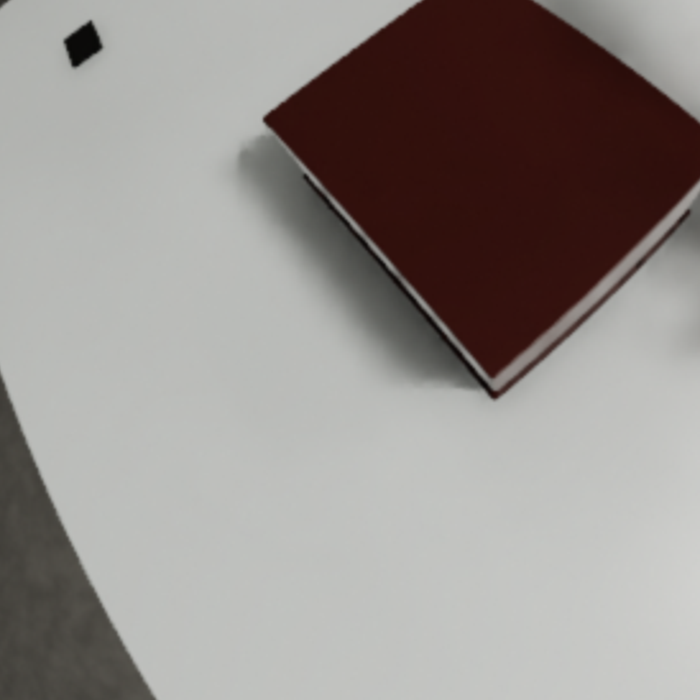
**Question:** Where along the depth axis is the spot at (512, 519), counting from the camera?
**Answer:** 21.1 centimetres

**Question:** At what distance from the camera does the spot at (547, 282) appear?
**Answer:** 17.6 centimetres

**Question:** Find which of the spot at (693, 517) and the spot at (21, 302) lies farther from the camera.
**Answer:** The spot at (21, 302)

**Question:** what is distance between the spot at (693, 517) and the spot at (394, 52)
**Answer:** 21.1 centimetres

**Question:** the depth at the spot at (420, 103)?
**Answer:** 20.2 centimetres

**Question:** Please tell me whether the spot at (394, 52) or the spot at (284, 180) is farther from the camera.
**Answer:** The spot at (284, 180)

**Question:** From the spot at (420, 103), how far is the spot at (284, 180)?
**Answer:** 8.8 centimetres

